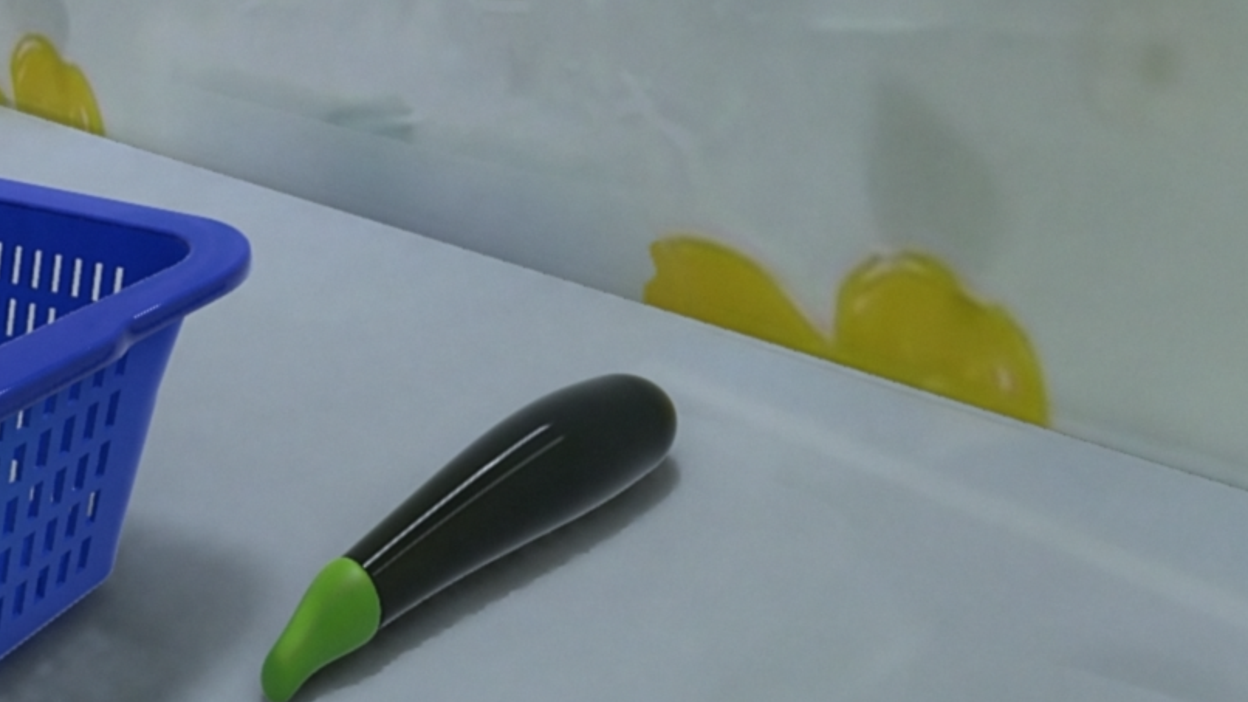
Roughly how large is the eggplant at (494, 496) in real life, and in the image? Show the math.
Real size ≈ 14.9 cm
Endpoints: (284, 628), (663, 391)
Apparent size = sqrt((663 - 284)^2 + (628 - 391)^2) = 447 px
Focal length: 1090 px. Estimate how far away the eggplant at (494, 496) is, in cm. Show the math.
Distance = focal length * real size / apparent size = 1090 * 14.9 / 447 = 36.3 cm
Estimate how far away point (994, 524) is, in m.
0.41
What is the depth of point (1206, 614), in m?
0.37
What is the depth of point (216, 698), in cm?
30.3
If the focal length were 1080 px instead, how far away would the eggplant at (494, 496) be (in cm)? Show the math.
Distance = focal length * real size / apparent size = 1080 * 14.9 / 447 = 36.0 cm
